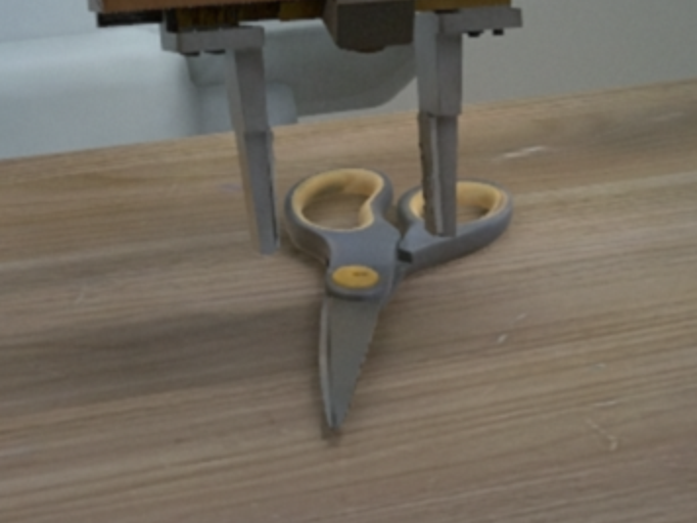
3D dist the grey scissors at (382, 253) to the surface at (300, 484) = 14.2 centimetres
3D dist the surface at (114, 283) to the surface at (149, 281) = 1.2 centimetres
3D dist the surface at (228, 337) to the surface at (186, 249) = 7.6 centimetres
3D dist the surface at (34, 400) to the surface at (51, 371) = 2.0 centimetres
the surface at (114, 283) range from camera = 67.1 centimetres
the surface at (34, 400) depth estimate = 59.0 centimetres
